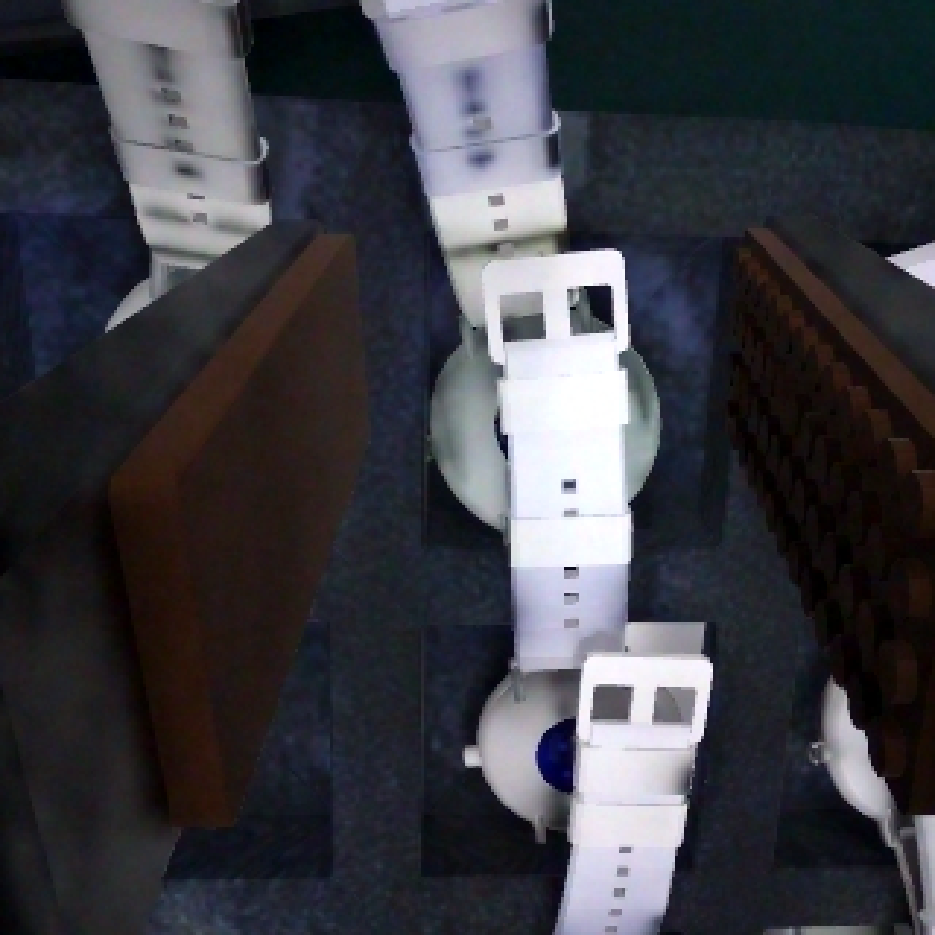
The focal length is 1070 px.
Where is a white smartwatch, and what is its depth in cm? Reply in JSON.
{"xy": [650, 799], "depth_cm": 21.1}
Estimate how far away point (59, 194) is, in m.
0.179
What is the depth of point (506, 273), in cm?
18.6
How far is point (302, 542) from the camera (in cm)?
7.2
